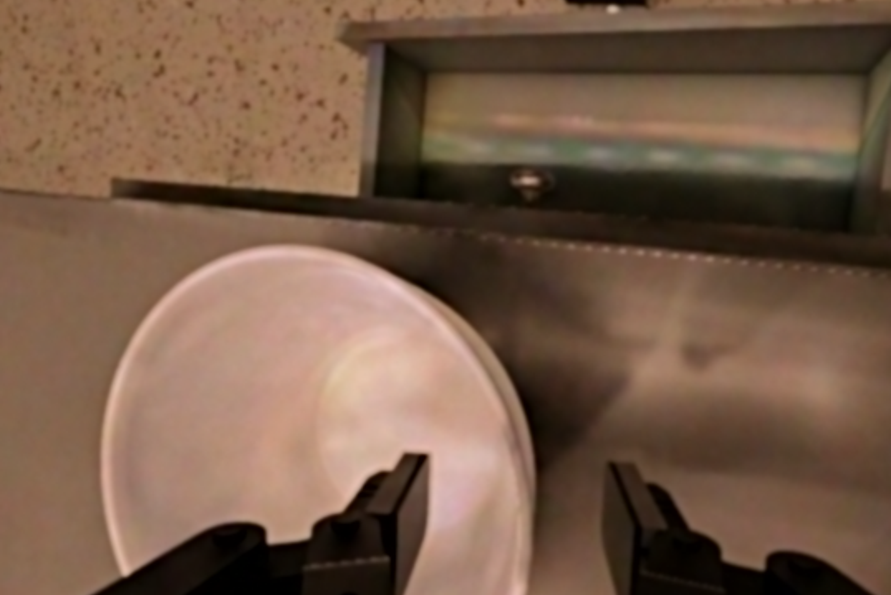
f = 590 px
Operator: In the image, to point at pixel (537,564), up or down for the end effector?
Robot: Down, as the camera sees it.
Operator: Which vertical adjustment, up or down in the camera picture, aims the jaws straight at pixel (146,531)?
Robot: Move down in the image.
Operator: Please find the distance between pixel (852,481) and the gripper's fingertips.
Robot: Roughly 100 mm.
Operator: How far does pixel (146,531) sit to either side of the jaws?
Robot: It comes to 108 mm to the left.
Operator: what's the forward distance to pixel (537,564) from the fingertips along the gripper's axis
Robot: Looks like 51 mm.
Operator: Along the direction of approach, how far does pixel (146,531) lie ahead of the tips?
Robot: 22 mm or so.
